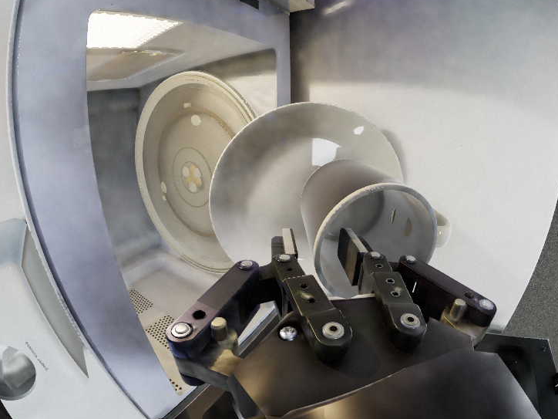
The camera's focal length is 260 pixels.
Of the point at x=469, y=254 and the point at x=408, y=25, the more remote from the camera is the point at x=469, y=254.
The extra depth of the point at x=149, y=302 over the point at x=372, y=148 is 8.4 cm.
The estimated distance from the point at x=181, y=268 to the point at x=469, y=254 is 39.0 cm.
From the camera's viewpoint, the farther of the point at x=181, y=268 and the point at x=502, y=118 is the point at x=181, y=268.
